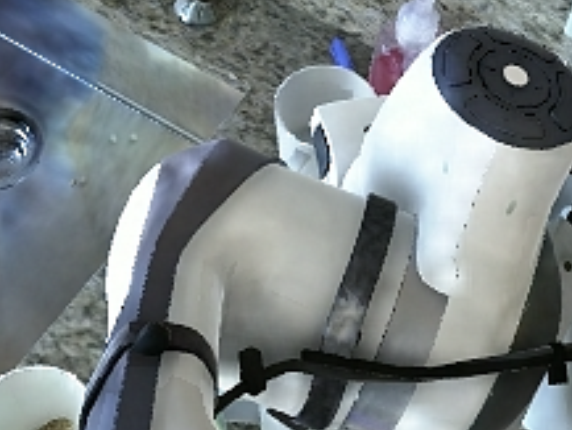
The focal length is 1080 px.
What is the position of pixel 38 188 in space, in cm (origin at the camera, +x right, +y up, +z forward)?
(-27.4, 3.0, 121.3)

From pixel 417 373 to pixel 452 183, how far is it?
2.91 inches

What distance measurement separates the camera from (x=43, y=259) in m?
1.17

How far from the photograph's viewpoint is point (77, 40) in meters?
1.23

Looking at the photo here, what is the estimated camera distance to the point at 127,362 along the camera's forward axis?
33.3 centimetres

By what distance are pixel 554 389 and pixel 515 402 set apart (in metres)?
0.37

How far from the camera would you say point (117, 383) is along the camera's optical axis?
12.94 inches

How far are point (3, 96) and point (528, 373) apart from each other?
3.173 ft

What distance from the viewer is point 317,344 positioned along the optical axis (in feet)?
1.36

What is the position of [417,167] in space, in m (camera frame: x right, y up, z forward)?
(0.055, 0.020, 0.446)

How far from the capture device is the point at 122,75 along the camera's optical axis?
1226 millimetres

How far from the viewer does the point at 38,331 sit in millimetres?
1127

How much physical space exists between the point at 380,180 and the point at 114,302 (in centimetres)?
13.3

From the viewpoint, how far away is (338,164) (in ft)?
1.85

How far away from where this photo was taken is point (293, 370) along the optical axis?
40.8 cm

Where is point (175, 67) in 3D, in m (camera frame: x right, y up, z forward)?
(-0.117, 0.157, 1.148)

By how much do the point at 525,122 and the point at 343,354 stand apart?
11.5 centimetres
